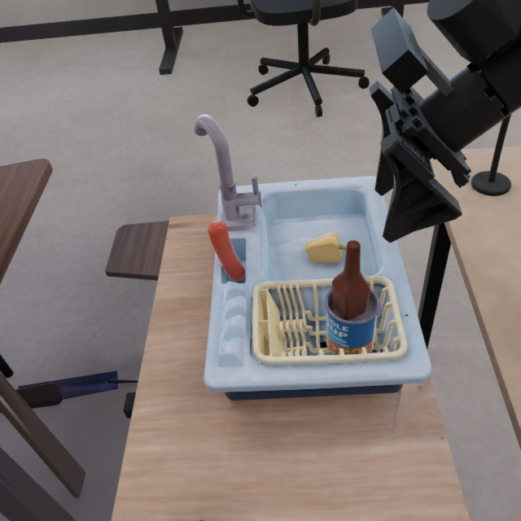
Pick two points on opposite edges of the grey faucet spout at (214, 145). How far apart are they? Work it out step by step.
Actual span ≈ 12.6 cm
Edge pixels: (202, 114), (236, 196)
Span in the image = √((236 − 202)² + (196 − 114)²) = 89 px
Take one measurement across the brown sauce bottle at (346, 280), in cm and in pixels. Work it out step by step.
Actual span ≈ 3.8 cm
Edge pixels: (332, 281), (364, 279)
Span in the image = √((364 − 332)² + (281 − 279)²) = 32 px
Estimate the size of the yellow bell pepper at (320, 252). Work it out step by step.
Actual span ≈ 5.4 cm
Edge pixels: (308, 258), (340, 244)
Span in the image = √((340 − 308)² + (258 − 244)²) = 35 px
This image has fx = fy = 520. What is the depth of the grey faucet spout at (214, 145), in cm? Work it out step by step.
Depth = focal length × actual span / span in the image = 520 × 12.6 / 89 = 73.6 cm
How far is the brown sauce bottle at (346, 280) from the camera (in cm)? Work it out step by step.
Depth = focal length × actual span / span in the image = 520 × 3.8 / 32 = 61.8 cm
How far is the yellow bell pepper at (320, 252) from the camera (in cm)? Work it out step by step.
Depth = focal length × actual span / span in the image = 520 × 5.4 / 35 = 80.2 cm
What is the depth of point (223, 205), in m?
0.789
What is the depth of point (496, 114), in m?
0.437
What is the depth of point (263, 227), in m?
0.831
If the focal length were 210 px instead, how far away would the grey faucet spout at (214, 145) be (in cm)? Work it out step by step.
Depth = focal length × actual span / span in the image = 210 × 12.6 / 89 = 29.7 cm
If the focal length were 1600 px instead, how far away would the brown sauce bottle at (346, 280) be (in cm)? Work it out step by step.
Depth = focal length × actual span / span in the image = 1600 × 3.8 / 32 = 190.0 cm
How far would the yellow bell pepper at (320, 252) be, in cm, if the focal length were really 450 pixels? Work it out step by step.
Depth = focal length × actual span / span in the image = 450 × 5.4 / 35 = 69.4 cm
